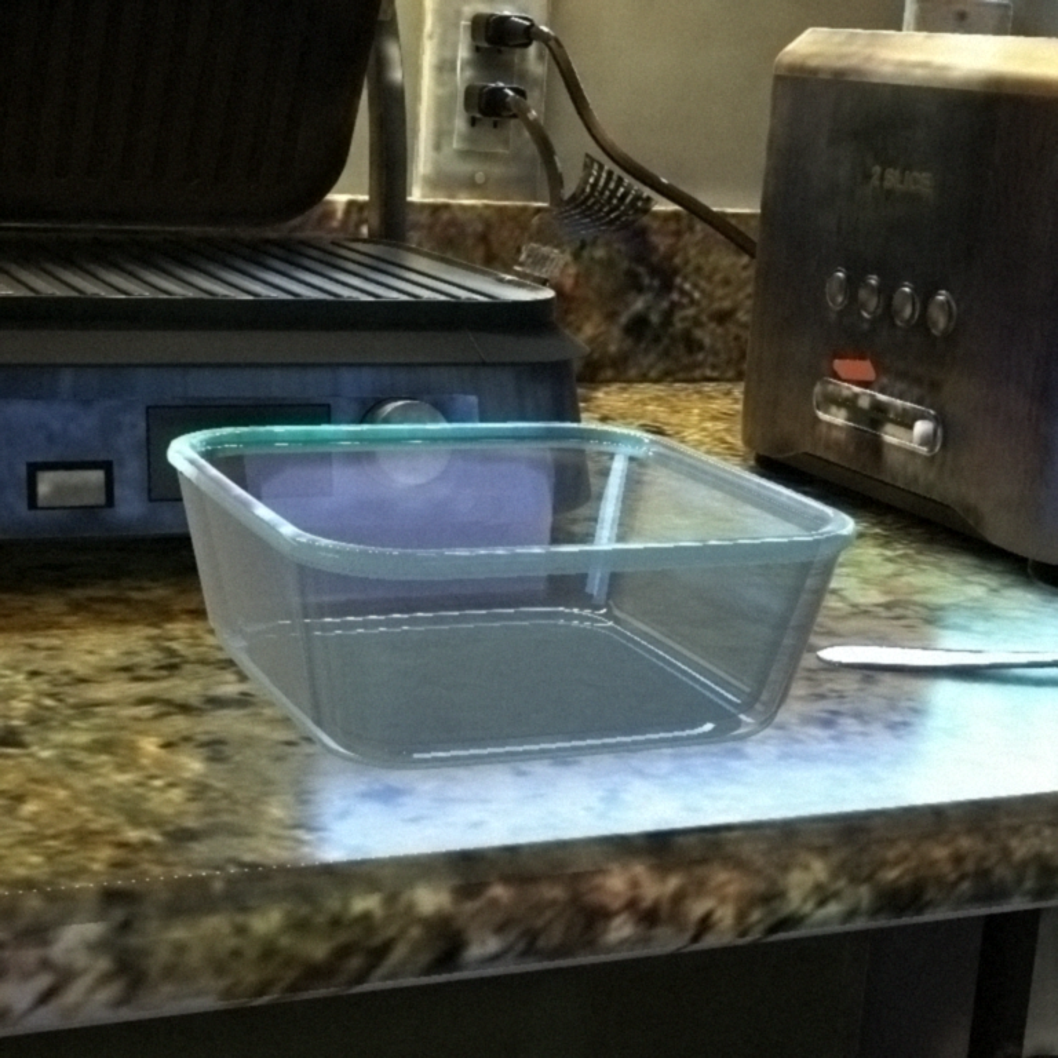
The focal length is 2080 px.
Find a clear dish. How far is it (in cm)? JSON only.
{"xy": [365, 588], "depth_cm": 50.3}
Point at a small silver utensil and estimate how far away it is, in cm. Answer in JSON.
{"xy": [937, 657], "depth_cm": 65.4}
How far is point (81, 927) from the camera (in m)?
0.444
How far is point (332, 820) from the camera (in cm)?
49.8
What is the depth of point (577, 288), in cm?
115.2
